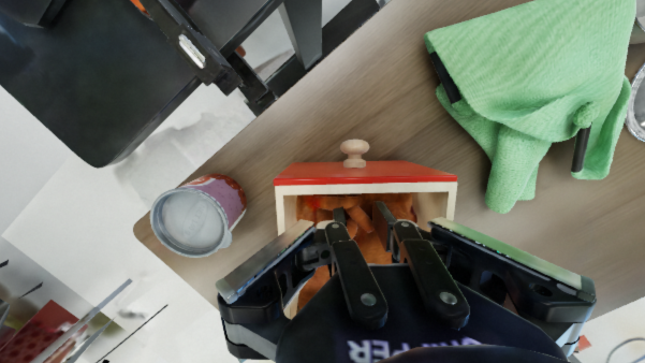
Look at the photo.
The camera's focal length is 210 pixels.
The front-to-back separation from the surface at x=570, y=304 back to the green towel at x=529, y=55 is 8 centimeters.
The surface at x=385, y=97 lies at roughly 20 centimeters from the camera.
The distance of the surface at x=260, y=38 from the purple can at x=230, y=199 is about 84 centimeters.
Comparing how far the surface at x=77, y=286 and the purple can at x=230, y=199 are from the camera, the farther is the surface at x=77, y=286.
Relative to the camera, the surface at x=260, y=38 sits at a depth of 81 centimeters.
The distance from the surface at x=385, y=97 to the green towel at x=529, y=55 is 10 centimeters.
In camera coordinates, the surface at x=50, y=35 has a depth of 16 centimeters.
